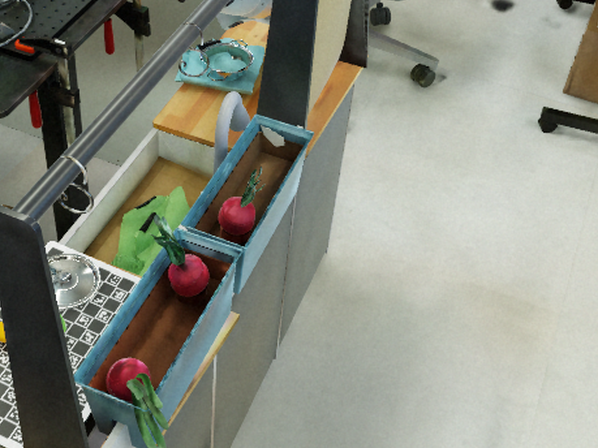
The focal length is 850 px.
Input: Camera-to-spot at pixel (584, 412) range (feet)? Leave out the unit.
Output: 6.2
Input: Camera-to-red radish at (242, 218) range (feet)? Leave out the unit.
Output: 3.8
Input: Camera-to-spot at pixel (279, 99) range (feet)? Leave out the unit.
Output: 4.5
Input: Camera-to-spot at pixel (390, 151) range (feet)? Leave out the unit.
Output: 7.8
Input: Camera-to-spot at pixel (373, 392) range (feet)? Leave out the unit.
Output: 6.1
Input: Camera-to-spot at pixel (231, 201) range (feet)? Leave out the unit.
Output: 3.9
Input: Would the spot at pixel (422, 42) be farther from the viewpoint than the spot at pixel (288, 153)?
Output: Yes.
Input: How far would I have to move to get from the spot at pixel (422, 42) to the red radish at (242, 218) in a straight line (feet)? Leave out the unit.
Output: 5.9
